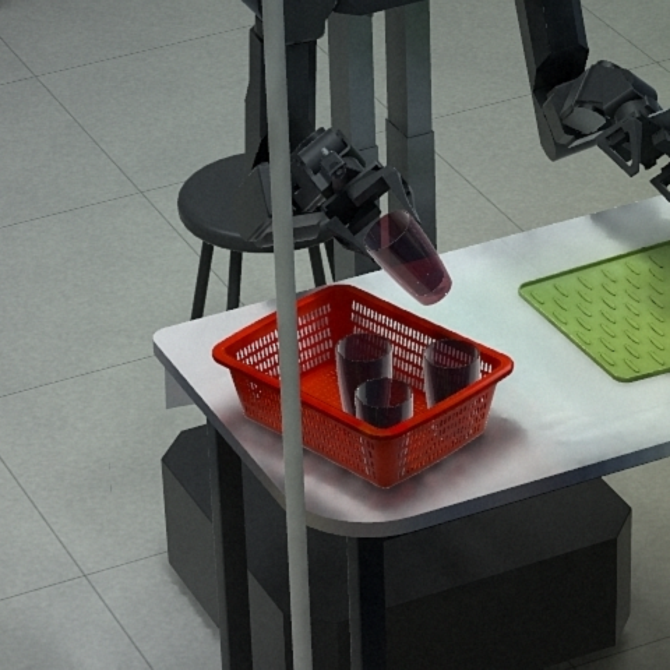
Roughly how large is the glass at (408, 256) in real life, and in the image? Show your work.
Real span ≈ 13.8 cm
Edges: (378, 220), (443, 298)
Span in pixels = √((443 - 378)² + (298 - 220)²) = 102 px
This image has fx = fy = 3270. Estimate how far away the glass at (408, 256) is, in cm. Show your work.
Depth = focal length · real span / span in pixels = 3270 · 13.8 / 102 = 442.4 cm
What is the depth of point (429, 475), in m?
4.368
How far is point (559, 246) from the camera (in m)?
4.878
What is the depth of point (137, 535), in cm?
558.9
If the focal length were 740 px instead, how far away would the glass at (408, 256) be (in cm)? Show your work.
Depth = focal length · real span / span in pixels = 740 · 13.8 / 102 = 100.1 cm
